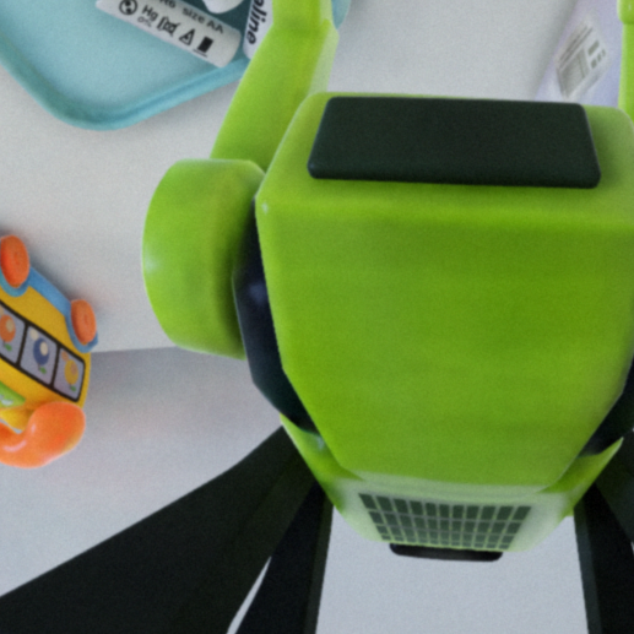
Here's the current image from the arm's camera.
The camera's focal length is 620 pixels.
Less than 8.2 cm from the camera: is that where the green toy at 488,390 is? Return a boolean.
true
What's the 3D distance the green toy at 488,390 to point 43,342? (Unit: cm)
31.2 cm
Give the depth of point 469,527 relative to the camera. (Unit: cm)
8.8 cm
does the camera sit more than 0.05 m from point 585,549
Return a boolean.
true
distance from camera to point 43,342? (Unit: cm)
31.1 cm
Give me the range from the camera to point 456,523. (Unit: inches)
3.4 in
